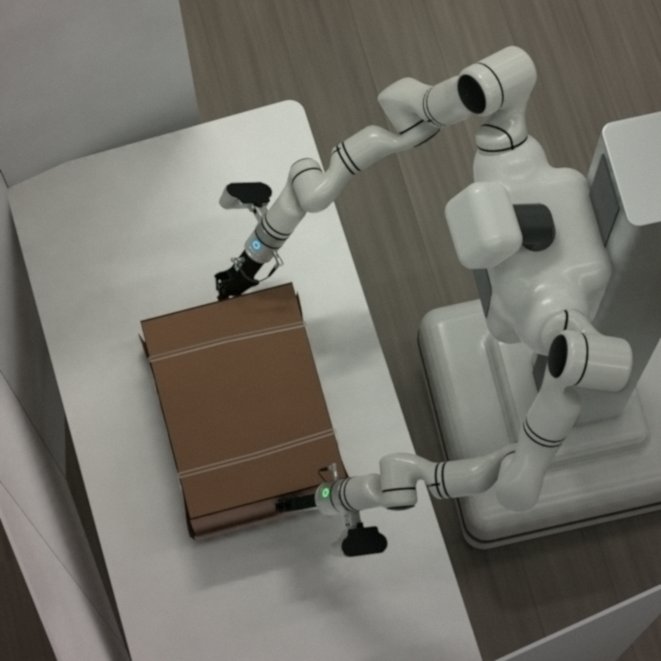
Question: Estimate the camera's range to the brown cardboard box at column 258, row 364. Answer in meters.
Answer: About 3.45 m.

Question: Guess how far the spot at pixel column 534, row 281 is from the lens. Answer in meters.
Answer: About 2.99 m.

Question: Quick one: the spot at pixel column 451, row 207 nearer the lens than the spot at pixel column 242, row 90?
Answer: Yep.

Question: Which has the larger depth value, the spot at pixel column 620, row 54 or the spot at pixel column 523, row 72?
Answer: The spot at pixel column 620, row 54.

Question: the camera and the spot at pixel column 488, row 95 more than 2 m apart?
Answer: Yep.

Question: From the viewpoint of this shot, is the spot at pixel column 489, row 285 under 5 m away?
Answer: Yep.

